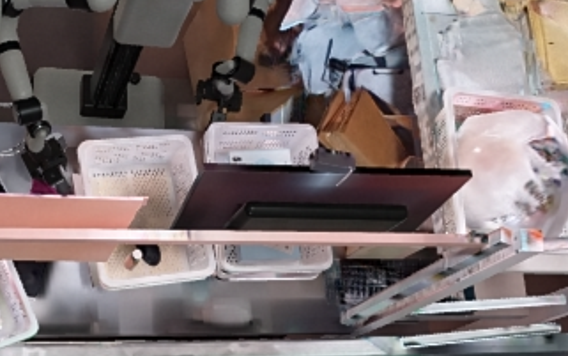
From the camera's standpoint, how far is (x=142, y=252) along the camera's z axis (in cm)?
235.8

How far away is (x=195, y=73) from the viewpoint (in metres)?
3.506

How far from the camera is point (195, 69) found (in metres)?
3.502

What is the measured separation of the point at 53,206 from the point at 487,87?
50.34 inches

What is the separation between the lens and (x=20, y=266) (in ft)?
7.502

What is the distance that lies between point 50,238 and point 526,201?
1037mm

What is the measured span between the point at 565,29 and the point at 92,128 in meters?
1.272

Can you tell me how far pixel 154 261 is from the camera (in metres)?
2.362

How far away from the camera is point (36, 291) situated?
2.278 m

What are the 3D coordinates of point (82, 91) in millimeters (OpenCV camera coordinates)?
(-699, -303, 3096)

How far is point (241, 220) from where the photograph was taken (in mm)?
1689

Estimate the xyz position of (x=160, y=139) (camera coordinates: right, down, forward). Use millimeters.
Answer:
(-330, -105, 2397)

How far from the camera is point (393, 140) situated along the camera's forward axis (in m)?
2.765

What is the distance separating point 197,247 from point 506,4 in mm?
1034

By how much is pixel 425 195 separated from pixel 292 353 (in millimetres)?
847

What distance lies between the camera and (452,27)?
2436mm

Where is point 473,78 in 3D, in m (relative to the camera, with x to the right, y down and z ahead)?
(0.466, -0.243, 2.389)

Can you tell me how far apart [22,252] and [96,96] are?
4.450 ft
